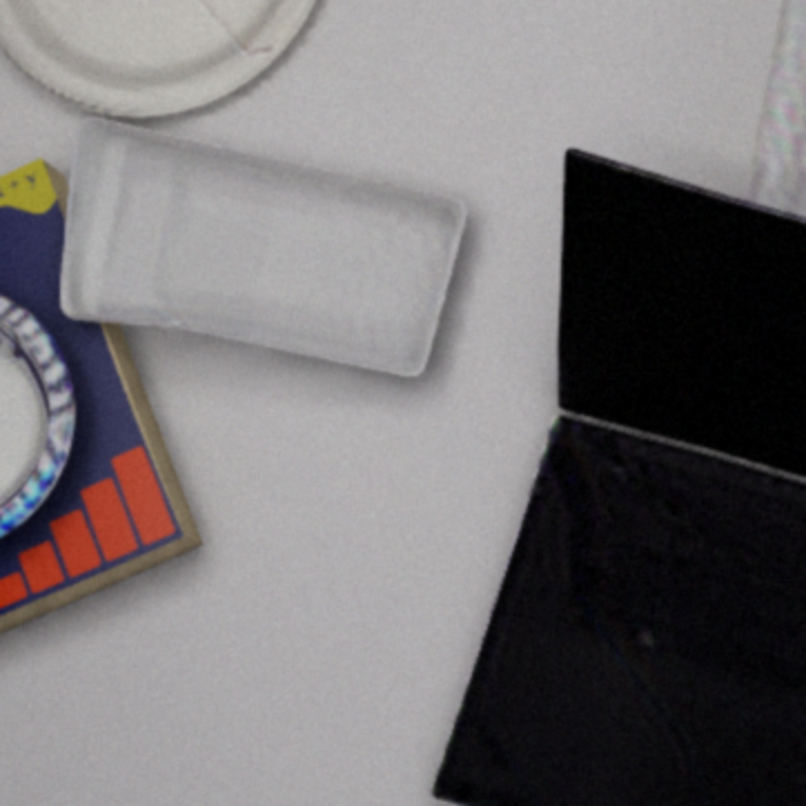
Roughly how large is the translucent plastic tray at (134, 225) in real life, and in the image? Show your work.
Physical size ≈ 22.3 cm
Edges: (67, 214), (445, 299)
Size in the image = sqrt((445 - 67)^2 + (299 - 214)^2) = 387 px
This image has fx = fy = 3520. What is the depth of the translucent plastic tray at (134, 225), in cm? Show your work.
Depth = focal length * physical size / size in the image = 3520 * 22.3 / 387 = 202.8 cm
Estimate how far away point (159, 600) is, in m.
2.038
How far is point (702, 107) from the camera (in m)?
2.056
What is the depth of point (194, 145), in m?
2.038
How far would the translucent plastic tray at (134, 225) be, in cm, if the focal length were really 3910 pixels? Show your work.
Depth = focal length * physical size / size in the image = 3910 * 22.3 / 387 = 225.3 cm
